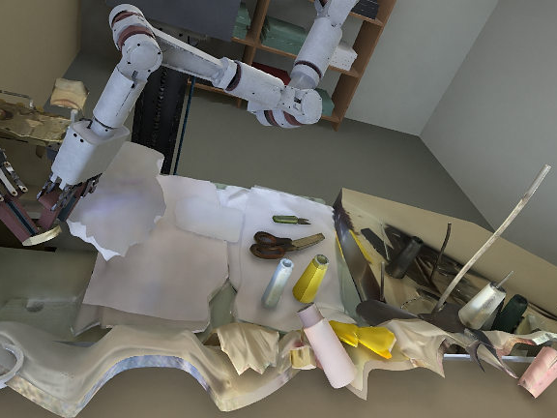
A straight line from the beige cloth seen at (x=256, y=347) to point (x=148, y=172) would be 527 mm long.
Looking through the camera, the beige ring seen at (x=36, y=238) is about 627 mm away.
From the viewpoint of this photo, the beige cloth seen at (x=256, y=347) is 580 mm away.
